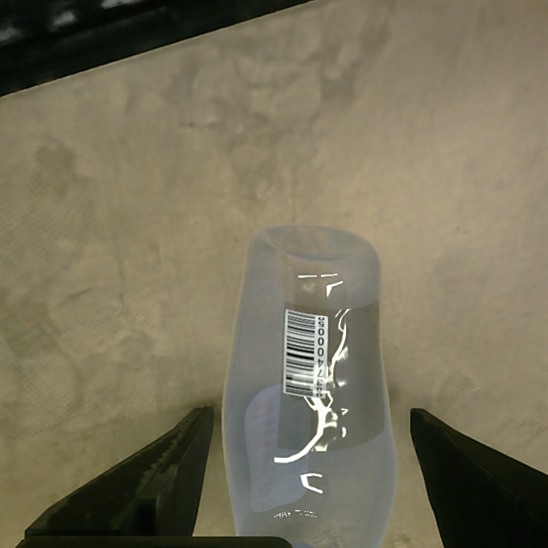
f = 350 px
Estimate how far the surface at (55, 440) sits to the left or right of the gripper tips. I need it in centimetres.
Left 12.0 centimeters
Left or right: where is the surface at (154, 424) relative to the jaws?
Left
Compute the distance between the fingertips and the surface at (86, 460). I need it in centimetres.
Approx. 11.1 centimeters
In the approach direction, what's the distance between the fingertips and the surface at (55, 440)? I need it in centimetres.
Approx. 1.6 centimeters
